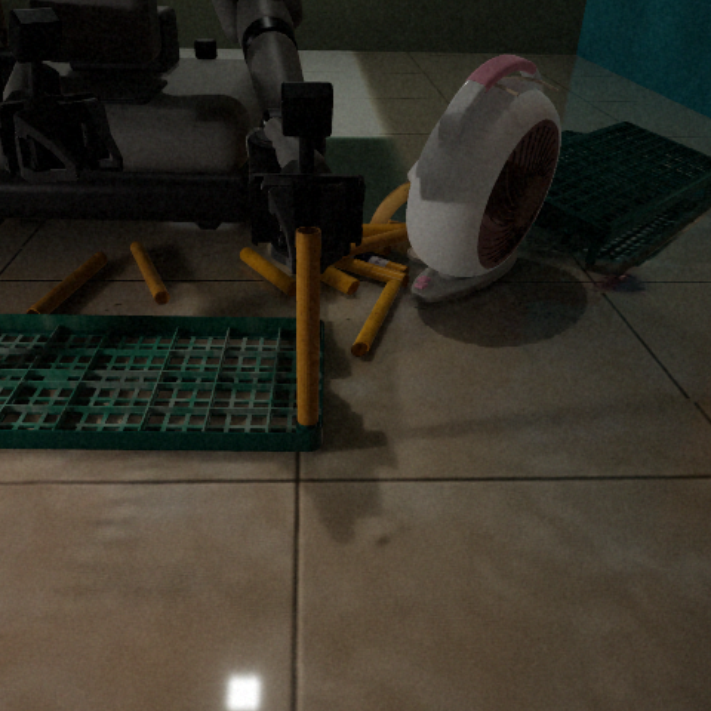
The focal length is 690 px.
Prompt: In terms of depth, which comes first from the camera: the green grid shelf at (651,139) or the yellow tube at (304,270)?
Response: yellow tube

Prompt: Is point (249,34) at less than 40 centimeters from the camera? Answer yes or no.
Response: No.

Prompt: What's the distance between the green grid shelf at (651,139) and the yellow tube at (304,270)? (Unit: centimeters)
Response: 110.2

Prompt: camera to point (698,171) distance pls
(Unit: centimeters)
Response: 130.4

